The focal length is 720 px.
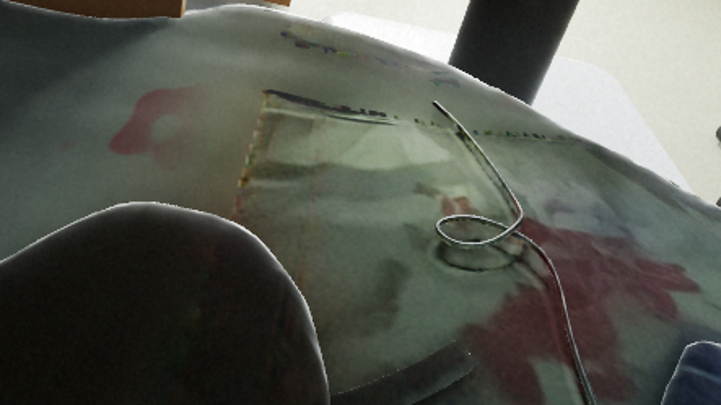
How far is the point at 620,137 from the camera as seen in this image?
40.91 inches

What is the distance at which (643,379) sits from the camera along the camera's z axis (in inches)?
15.38

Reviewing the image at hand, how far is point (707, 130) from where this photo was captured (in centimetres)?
177.8

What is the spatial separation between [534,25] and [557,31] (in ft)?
0.125

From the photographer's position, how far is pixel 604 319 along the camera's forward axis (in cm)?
42.4

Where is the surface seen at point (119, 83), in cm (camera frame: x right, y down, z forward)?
(-16.2, -8.0, 48.1)

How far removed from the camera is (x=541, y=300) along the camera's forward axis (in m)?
0.423

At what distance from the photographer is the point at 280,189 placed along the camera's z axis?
0.441m

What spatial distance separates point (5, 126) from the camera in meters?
0.424

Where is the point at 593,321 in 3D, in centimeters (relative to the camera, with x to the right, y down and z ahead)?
(13.7, 7.0, 42.1)

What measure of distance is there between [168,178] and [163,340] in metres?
0.155

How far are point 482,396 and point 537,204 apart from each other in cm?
18.6

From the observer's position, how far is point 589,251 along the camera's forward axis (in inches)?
18.62

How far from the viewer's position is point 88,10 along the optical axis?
57.6 cm

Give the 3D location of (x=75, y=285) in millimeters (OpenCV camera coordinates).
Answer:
(-119, 35, 298)
